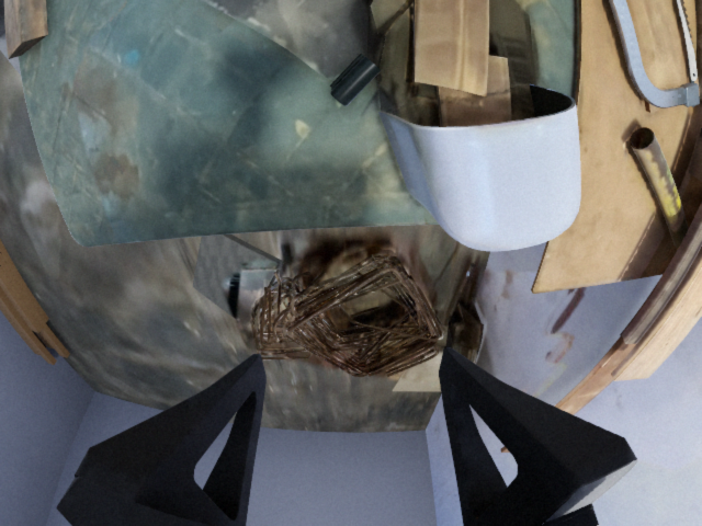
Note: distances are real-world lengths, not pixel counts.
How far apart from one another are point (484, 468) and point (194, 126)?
0.254 m

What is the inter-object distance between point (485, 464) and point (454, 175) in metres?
0.120

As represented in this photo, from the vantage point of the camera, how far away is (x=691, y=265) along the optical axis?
6.63 inches

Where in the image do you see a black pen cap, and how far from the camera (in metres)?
[354, 70], 0.159 metres

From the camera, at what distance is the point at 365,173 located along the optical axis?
213mm

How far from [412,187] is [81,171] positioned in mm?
296

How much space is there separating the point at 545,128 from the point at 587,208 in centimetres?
16.5

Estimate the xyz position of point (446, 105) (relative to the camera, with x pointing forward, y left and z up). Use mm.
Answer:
(172, -61, 100)

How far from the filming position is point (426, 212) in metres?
0.231

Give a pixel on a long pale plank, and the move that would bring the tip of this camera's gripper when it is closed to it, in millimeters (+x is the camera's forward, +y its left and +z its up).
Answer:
(648,350), offset (116, -347, -62)

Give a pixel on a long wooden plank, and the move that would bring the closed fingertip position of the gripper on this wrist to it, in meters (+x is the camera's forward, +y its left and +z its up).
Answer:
(648, 317), offset (0.101, -0.315, -0.018)

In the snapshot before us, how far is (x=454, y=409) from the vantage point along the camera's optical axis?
95 mm

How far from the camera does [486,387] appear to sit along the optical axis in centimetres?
7.4

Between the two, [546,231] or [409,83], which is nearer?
[546,231]

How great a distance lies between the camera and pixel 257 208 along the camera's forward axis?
0.759ft

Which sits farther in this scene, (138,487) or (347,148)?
(347,148)

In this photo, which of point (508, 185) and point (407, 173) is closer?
point (508, 185)

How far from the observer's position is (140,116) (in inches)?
7.05

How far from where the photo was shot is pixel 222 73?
16.7 centimetres

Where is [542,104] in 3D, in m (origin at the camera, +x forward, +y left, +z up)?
(0.159, -0.127, 0.106)
